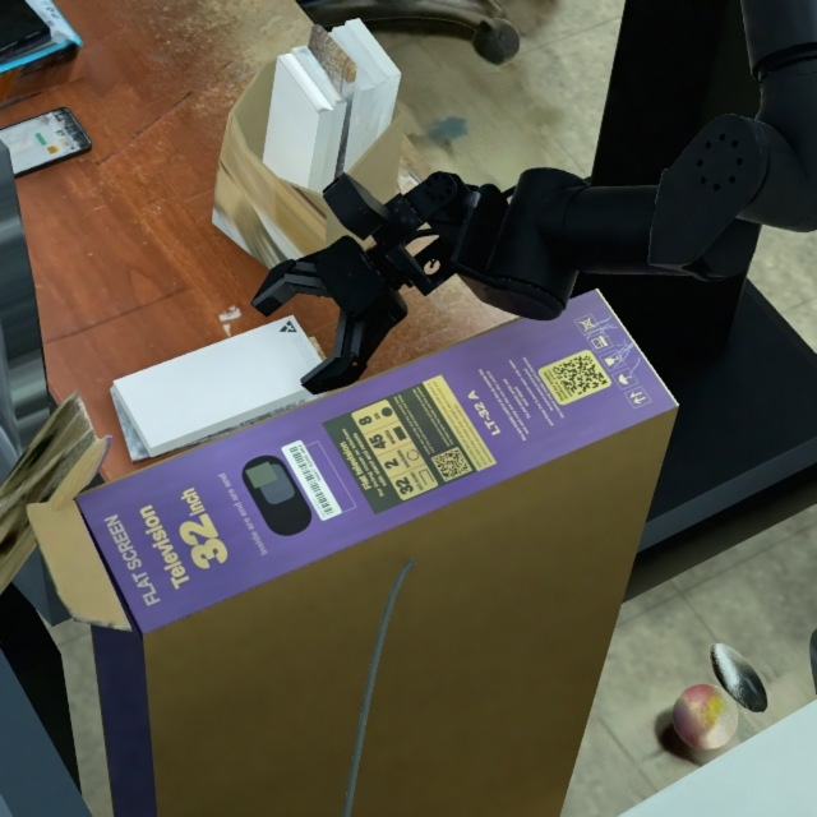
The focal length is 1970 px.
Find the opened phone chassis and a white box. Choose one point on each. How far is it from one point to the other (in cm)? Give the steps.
Opened phone chassis: at (55, 121), depth ≈ 201.1 cm
White box: at (263, 363), depth ≈ 181.6 cm
Gap across the image ≈ 33.9 cm
Depth gap = 201.1 - 181.6 = 19.5 cm
Straight-line distance = sqrt(gap across the image^2 + depth gap^2) = sqrt(33.9^2 + 19.5^2) = 39.1 cm
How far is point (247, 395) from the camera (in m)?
1.793
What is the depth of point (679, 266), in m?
1.555
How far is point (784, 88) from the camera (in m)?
1.524
